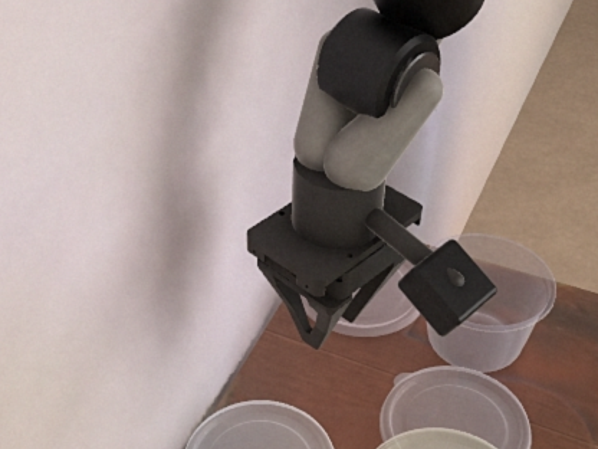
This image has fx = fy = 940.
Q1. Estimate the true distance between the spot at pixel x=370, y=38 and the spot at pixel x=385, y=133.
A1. About 5.3cm.

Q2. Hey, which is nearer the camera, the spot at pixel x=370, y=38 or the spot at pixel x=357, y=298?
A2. The spot at pixel x=370, y=38.

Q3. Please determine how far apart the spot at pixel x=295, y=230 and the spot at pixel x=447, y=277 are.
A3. About 10.2cm.

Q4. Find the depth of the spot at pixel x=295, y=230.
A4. About 58.4cm.

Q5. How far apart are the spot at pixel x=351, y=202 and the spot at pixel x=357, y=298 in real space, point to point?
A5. About 11.7cm.

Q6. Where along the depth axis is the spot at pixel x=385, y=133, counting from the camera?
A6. About 52.8cm.

